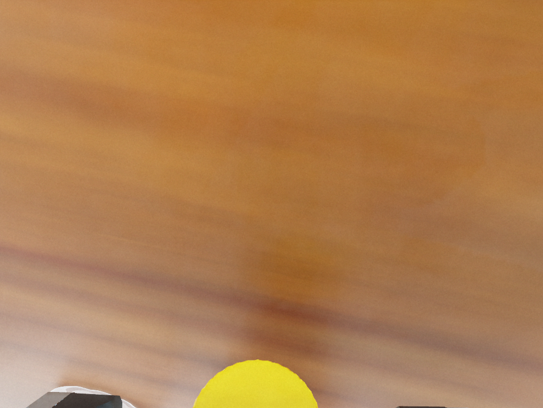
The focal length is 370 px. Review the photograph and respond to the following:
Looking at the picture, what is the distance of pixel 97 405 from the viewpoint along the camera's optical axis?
72 mm

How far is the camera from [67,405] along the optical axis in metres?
0.07

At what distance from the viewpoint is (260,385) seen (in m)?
0.09

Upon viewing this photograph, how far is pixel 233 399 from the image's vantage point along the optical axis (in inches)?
3.37

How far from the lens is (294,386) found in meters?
0.09

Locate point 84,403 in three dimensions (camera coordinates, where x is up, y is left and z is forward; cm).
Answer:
(-4.0, 3.6, 7.2)

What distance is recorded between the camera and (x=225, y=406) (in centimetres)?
8.4

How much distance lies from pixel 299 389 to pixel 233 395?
16 mm

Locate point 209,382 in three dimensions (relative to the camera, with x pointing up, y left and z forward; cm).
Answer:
(-4.4, 1.5, 8.9)

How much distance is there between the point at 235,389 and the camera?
0.286ft

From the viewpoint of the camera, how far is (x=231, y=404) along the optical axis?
8.5cm

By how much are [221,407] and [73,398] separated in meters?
0.03

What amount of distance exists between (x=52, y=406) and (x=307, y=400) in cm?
5.3

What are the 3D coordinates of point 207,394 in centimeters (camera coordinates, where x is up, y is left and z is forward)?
(-4.5, 1.5, 8.6)

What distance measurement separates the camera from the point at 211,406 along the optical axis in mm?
84
